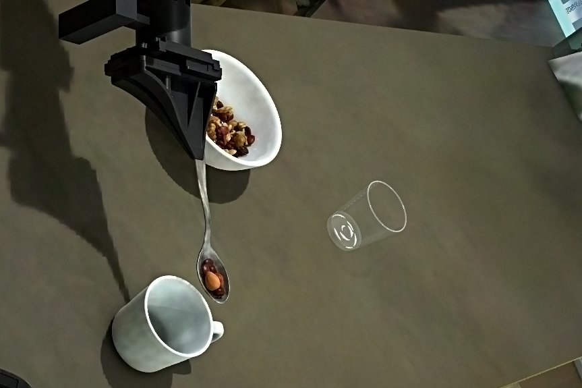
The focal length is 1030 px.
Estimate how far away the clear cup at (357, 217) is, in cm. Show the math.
Actual span ≈ 10.8 cm
Opposite edges: (327, 229), (401, 200)
Apparent span = √((401 - 327)² + (229 - 200)²) = 79 px
Depth = focal length · actual span / apparent span = 1030 · 10.8 / 79 = 140.8 cm
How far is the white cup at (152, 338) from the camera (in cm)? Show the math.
Actual span ≈ 10.7 cm
Opposite edges: (125, 362), (202, 296)
Apparent span = √((202 - 125)² + (362 - 296)²) = 101 px
Depth = focal length · actual span / apparent span = 1030 · 10.7 / 101 = 109.1 cm
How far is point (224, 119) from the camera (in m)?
1.333
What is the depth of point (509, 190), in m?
1.845
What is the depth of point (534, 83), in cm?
211.4
